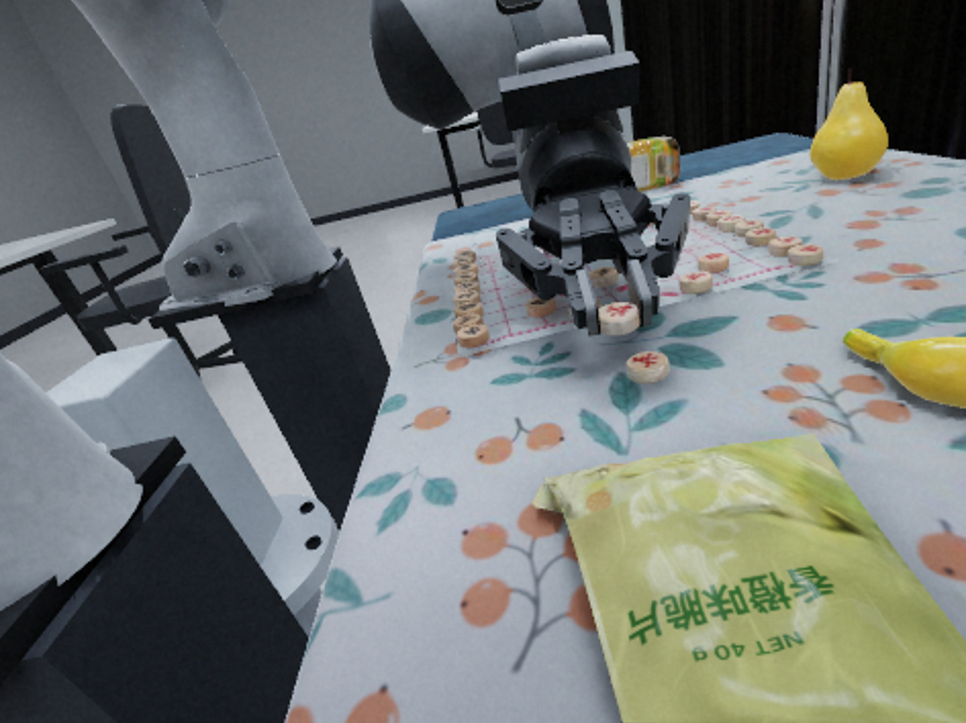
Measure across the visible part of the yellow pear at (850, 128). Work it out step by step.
Real span ~ 6.9 cm
Opposite edges: (827, 117), (887, 147)
Span in the image = sqrt((887 - 827)**2 + (147 - 117)**2) = 67 px
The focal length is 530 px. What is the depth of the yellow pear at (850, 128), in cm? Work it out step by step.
Distance = focal length * real span / span in the image = 530 * 6.9 / 67 = 54.6 cm
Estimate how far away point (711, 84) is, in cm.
111.0
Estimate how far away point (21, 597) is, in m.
0.247
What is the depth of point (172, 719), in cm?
29.3
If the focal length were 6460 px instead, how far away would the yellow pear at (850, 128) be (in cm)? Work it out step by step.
Distance = focal length * real span / span in the image = 6460 * 6.9 / 67 = 665.3 cm
